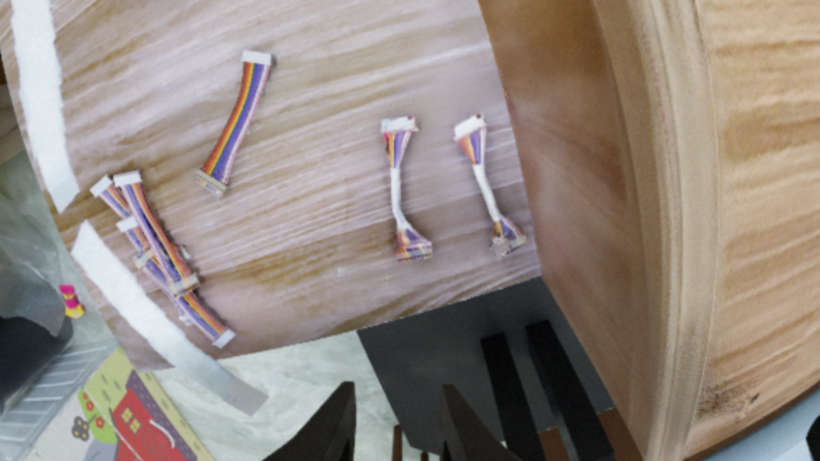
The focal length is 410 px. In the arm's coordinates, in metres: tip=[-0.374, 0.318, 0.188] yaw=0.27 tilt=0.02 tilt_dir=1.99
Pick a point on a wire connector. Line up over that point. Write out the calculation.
Wire connector: pixel (468, 130)
Where the gripper would land: (403, 196)
Gap right in the image: about 0.041 m
Gap up in the image: about 0.049 m
Image right, in the arm's axes = (cos(yaw), sin(yaw)) = (cos(0.27), sin(0.27)) = (0.964, 0.267)
Image up, in the arm's axes = (-sin(yaw), cos(yaw)) = (-0.267, 0.964)
Move = gap right * image right + gap up * image up = 0.041 * (0.964, 0.267) + 0.049 * (-0.267, 0.964) = (0.026, 0.058) m
New position = tip + move = (-0.374, 0.318) + (0.026, 0.058) = (-0.348, 0.376) m
Length of the move = sqrt(0.026^2 + 0.058^2) = 0.064 m
Lined up before the move (within 0.02 m)? 0.064 >= 0.02, so no
